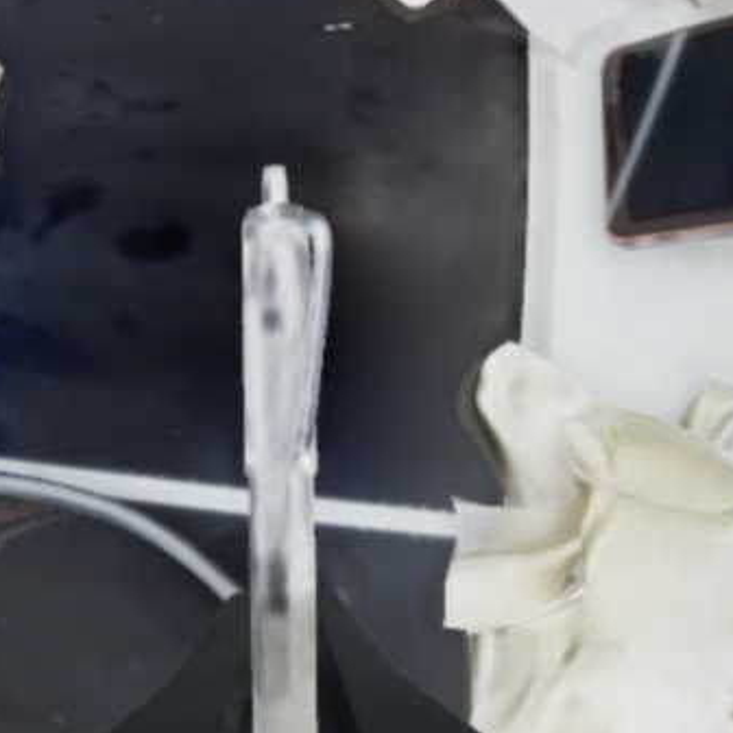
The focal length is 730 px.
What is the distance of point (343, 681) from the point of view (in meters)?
0.075

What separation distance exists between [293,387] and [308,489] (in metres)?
0.016

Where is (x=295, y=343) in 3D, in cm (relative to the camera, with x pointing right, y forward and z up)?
(-1.1, 11.2, 0.4)

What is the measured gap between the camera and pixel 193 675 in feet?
0.247

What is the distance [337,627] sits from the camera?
92 mm

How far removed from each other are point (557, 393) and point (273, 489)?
11.8cm

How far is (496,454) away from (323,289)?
0.346 feet

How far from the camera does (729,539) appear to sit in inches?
7.64

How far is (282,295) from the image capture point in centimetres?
11.3

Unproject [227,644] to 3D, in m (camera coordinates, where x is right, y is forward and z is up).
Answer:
(-0.017, 0.085, -0.035)

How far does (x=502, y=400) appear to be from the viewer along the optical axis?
0.647ft

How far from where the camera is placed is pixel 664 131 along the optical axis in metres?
0.215

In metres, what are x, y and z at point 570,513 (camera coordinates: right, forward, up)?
(0.056, 0.189, -0.039)

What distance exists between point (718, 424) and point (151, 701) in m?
0.198

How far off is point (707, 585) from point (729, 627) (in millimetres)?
15

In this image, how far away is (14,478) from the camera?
0.177 meters

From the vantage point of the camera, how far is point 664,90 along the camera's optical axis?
0.217m
